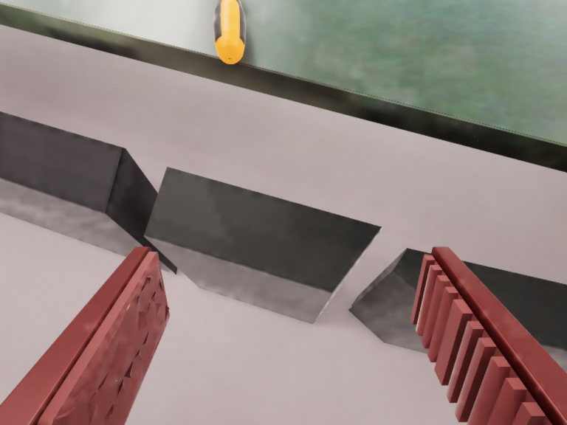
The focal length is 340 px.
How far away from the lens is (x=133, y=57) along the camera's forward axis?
0.969 feet

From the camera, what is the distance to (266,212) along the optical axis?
57.3 cm

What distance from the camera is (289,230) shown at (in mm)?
559

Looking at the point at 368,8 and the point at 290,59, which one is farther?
the point at 368,8

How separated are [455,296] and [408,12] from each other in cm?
29.1

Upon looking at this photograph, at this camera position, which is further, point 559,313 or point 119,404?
point 559,313

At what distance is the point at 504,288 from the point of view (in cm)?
52.0

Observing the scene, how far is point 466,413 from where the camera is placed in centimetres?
6.5

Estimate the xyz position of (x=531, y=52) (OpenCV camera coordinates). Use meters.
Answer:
(0.193, -0.124, 0.267)

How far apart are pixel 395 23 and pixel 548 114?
0.133 meters

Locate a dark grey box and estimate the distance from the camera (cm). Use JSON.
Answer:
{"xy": [277, 235], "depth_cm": 55.6}

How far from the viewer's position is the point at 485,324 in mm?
63

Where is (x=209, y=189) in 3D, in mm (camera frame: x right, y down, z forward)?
(-127, -39, 590)

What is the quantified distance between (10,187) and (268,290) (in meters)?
0.516

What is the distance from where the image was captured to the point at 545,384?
0.050 metres

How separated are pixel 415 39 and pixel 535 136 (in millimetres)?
115

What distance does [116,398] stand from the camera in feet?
0.206

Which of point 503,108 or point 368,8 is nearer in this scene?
point 503,108
